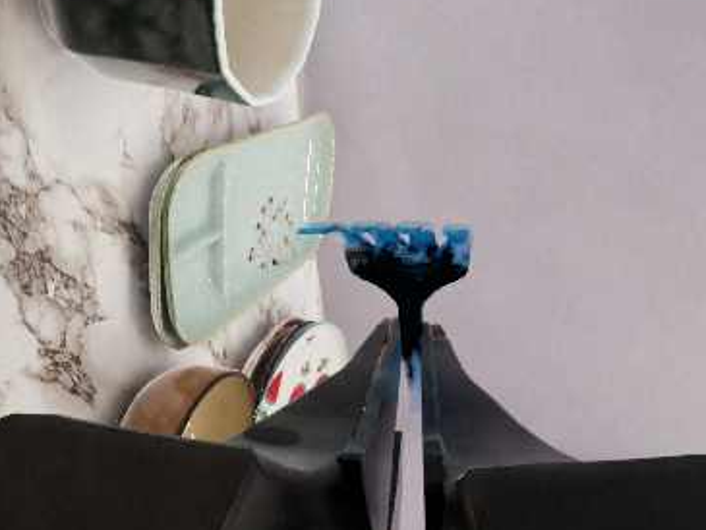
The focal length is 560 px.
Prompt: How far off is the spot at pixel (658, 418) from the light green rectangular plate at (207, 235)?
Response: ~26.9 inches

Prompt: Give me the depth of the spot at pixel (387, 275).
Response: ~4.5 inches

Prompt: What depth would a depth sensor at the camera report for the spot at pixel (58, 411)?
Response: ~11.4 inches

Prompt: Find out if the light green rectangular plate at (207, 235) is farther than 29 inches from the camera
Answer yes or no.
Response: No

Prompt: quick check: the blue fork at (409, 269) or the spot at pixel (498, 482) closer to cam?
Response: The spot at pixel (498, 482)

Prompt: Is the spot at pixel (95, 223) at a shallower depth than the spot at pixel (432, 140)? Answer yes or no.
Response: Yes

